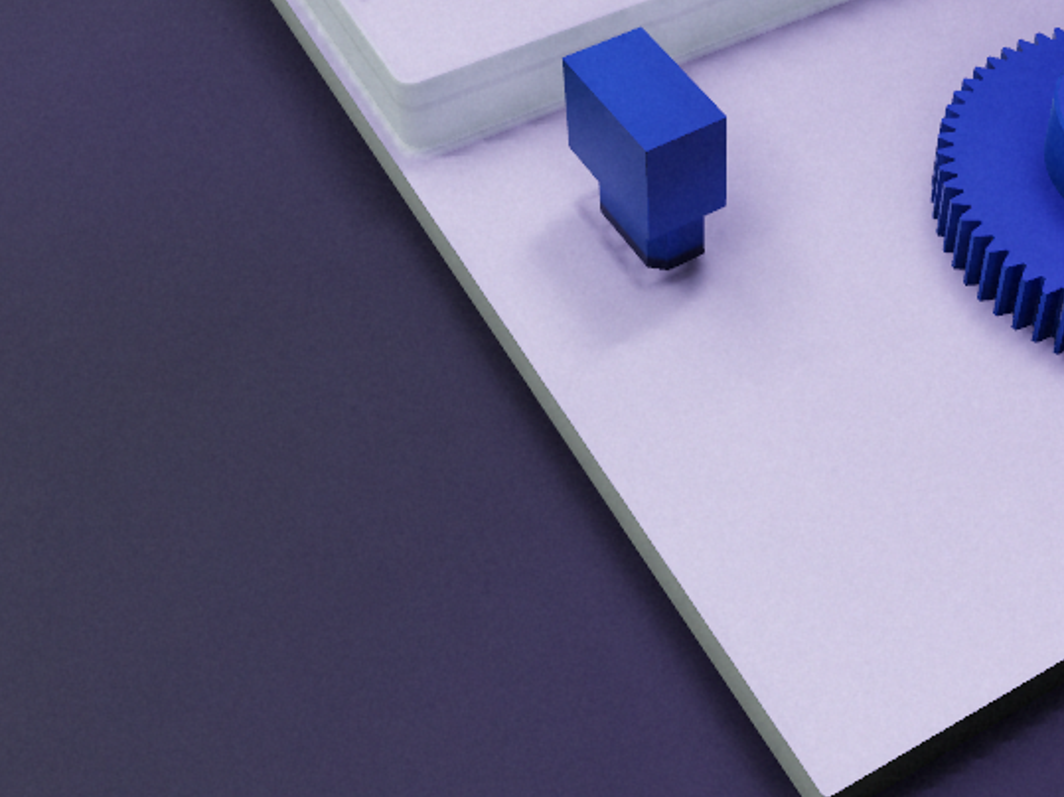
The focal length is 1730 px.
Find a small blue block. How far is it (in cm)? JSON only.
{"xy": [650, 148], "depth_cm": 21.4}
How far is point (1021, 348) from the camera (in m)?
0.23
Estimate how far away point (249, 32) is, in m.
0.28
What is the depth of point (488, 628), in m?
0.20
